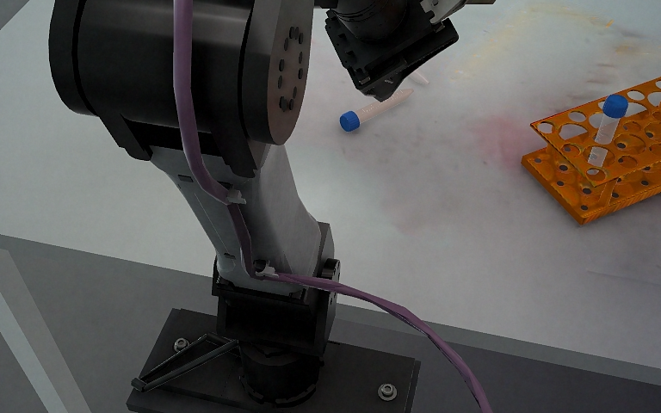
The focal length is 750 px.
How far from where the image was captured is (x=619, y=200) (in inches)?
29.17

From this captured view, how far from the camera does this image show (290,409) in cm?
59.0

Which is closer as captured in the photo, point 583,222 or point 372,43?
point 372,43

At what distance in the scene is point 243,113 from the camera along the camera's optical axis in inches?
11.29

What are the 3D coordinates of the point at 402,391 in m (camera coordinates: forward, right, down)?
(0.598, 0.057, 0.148)

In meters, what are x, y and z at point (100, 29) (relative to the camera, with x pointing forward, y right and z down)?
(0.288, -0.089, -0.068)

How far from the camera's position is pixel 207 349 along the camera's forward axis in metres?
0.627

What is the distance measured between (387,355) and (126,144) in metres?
0.352

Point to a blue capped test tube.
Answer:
(399, 94)

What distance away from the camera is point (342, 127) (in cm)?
83.7

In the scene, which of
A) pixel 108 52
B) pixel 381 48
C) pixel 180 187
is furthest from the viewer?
pixel 381 48

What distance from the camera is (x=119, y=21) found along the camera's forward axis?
287mm

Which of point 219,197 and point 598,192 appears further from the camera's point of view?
point 598,192

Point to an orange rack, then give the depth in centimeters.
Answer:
[577, 169], 70.9 centimeters

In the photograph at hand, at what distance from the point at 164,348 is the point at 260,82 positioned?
40.4 cm

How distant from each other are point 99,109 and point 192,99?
53 millimetres

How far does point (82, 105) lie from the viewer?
0.308 m

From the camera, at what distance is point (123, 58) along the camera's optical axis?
11.33 inches
